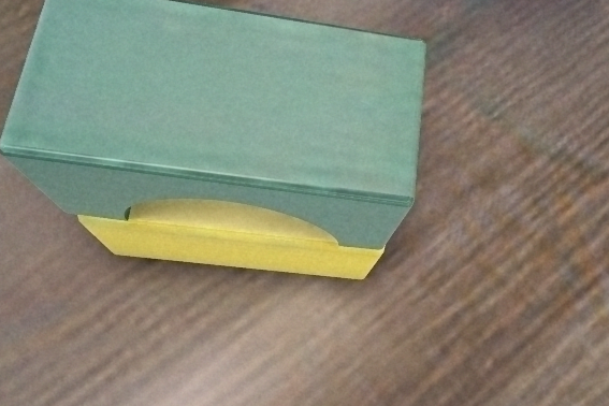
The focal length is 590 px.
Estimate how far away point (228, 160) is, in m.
0.09
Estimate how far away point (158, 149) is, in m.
0.09
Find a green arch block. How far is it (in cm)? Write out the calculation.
Location: (89, 92)
Edges: (16, 90), (418, 144)
Apparent size = sqrt((418 - 16)**2 + (144 - 90)**2) = 406 px
Actual size ~ 6.0 cm
Distance = focal length * actual size / apparent size = 590 * 6.0 / 406 = 8.7 cm
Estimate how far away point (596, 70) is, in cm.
17.6
